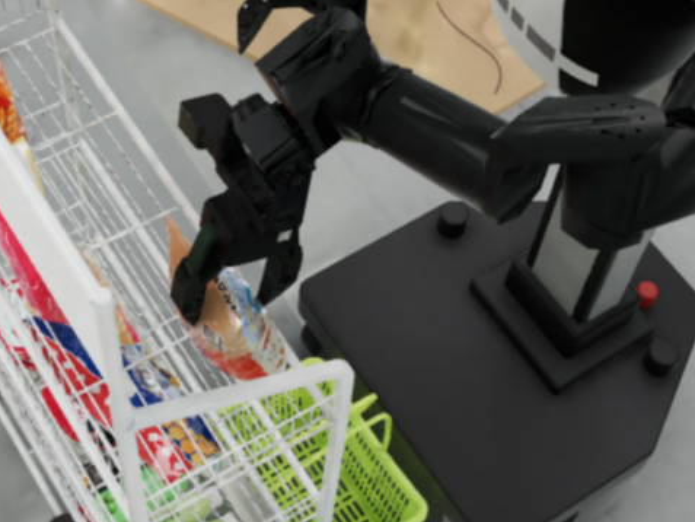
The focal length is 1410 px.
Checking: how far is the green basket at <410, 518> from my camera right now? Around 7.8 feet.
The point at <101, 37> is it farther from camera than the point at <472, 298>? Yep
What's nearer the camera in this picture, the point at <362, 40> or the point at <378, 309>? The point at <362, 40> is closer.
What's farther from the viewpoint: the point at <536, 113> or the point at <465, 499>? Looks like the point at <465, 499>.
